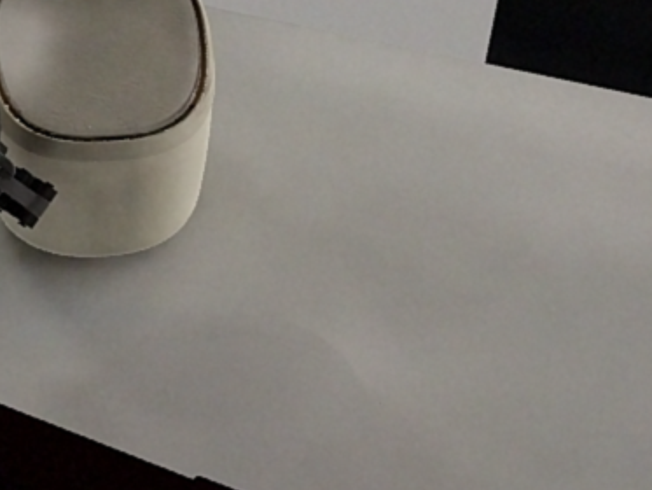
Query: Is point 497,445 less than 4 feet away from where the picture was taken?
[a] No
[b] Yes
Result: [a]
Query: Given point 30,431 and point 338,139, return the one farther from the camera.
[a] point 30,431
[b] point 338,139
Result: [b]
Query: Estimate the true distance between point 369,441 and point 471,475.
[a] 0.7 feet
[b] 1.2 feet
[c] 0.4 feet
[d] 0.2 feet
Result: [d]
